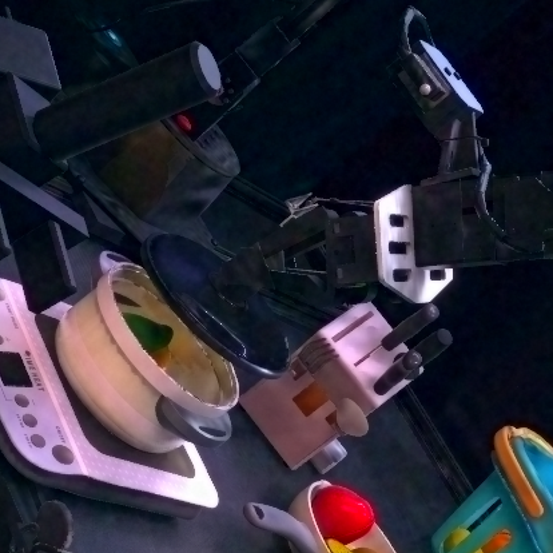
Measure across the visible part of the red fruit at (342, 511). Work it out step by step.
Real span ≈ 4.0 cm
Edge pixels: (333, 484), (349, 532)
Span in the image = √((349 − 333)² + (532 − 484)²) = 51 px
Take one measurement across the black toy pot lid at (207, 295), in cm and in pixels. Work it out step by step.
Real span ≈ 11.8 cm
Edge pixels: (141, 243), (291, 363)
Span in the image = √((291 − 141)² + (363 − 243)²) = 192 px
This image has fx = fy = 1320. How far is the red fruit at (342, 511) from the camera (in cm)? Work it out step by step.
Distance from the camera = focal length × real span / span in the image = 1320 × 4.0 / 51 = 103.5 cm
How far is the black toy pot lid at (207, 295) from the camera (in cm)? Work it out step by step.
Distance from the camera = focal length × real span / span in the image = 1320 × 11.8 / 192 = 81.1 cm
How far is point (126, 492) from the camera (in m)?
0.79
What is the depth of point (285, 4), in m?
1.27
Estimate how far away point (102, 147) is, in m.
1.09
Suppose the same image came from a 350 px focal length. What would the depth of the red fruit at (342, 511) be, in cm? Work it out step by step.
Distance from the camera = focal length × real span / span in the image = 350 × 4.0 / 51 = 27.5 cm
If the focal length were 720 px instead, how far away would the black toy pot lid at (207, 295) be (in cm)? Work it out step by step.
Distance from the camera = focal length × real span / span in the image = 720 × 11.8 / 192 = 44.2 cm
